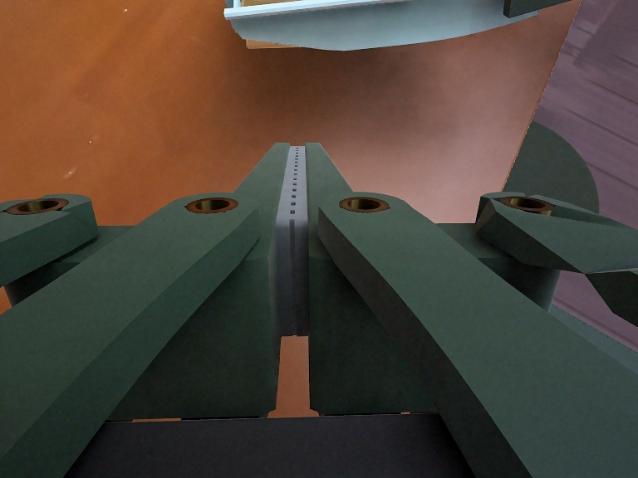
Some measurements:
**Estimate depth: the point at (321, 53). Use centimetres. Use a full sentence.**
In this image, the depth of the point at (321, 53) is roughly 23.8 centimetres.

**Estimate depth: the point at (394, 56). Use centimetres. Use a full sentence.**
In this image, the depth of the point at (394, 56) is roughly 24.0 centimetres.

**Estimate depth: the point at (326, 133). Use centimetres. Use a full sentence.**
In this image, the depth of the point at (326, 133) is roughly 22.2 centimetres.

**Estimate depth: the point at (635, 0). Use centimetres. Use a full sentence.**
In this image, the depth of the point at (635, 0) is roughly 125.1 centimetres.

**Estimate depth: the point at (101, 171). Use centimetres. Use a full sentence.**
In this image, the depth of the point at (101, 171) is roughly 20.9 centimetres.

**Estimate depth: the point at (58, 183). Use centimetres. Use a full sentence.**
In this image, the depth of the point at (58, 183) is roughly 20.6 centimetres.

